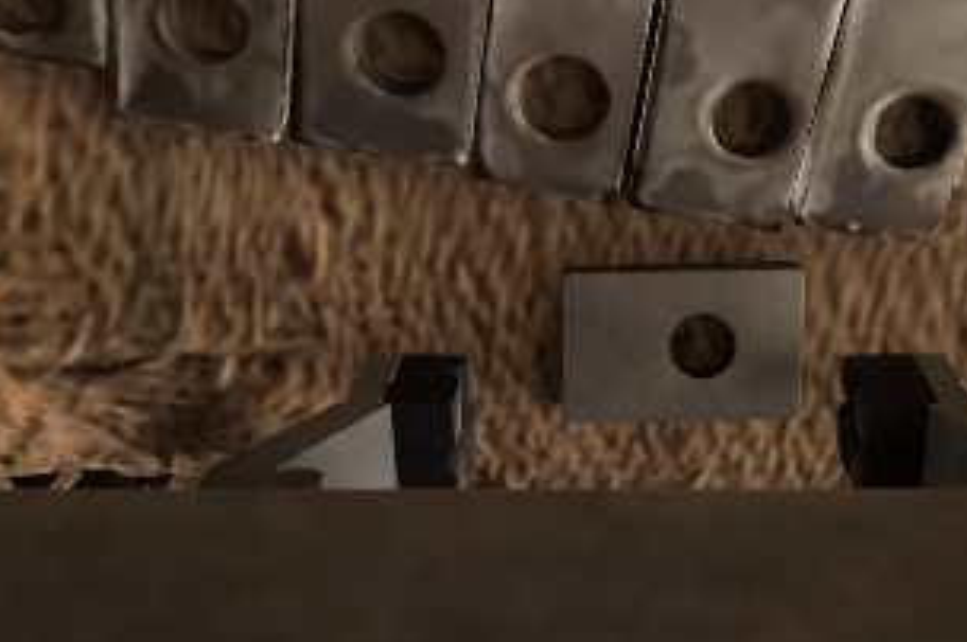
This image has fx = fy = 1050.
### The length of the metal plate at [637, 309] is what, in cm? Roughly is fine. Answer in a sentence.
Lengthwise, the metal plate at [637, 309] comes in at around 4 centimetres.

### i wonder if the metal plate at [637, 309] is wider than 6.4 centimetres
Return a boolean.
false

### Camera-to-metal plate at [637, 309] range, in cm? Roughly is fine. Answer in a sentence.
The depth at the metal plate at [637, 309] is 16 centimetres.

